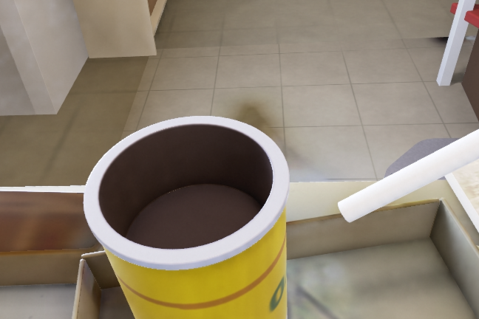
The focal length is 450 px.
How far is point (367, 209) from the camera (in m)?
0.30
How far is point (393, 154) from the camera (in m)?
1.72
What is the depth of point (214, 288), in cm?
26.1
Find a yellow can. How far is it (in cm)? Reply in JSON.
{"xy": [206, 259], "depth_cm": 23.9}
